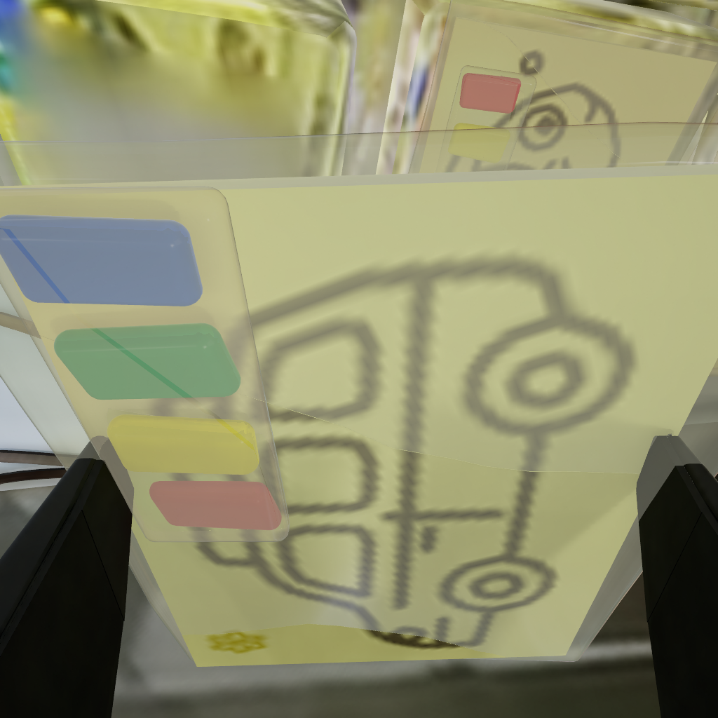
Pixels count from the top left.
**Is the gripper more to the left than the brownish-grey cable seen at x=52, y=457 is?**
no

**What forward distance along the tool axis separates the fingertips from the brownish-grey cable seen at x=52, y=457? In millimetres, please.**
228

